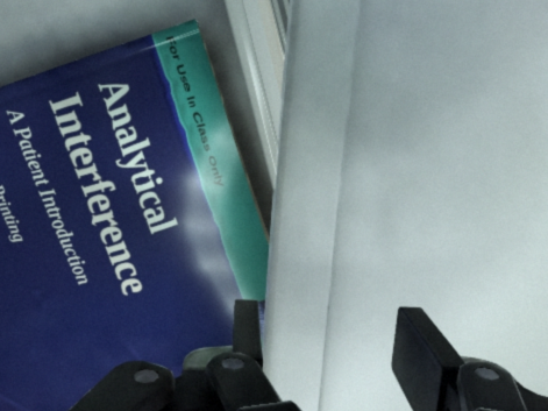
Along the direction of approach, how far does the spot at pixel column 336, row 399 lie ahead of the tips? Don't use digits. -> fifty-three millimetres
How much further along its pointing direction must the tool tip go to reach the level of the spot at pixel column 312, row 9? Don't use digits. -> forty-seven millimetres
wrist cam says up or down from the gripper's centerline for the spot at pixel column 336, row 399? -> down
